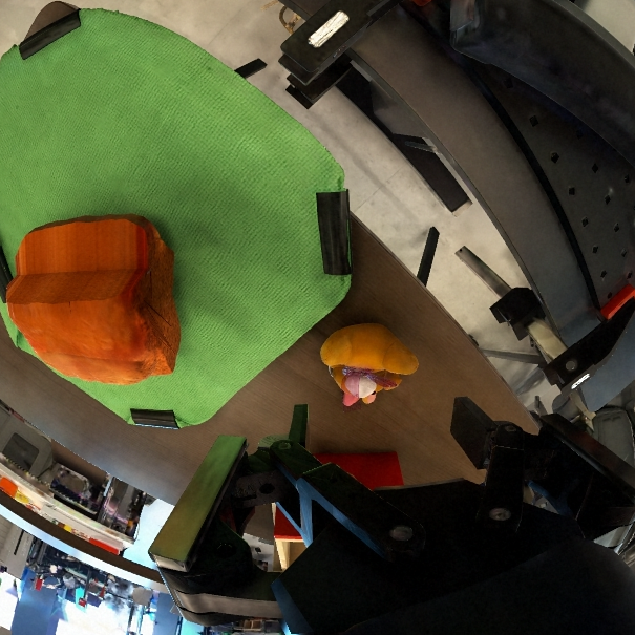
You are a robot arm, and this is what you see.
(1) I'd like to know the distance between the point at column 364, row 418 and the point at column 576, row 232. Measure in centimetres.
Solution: About 21.8 centimetres.
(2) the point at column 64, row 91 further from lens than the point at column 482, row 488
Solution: yes
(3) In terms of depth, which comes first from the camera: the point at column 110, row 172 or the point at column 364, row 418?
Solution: Pretty sure it's the point at column 110, row 172.
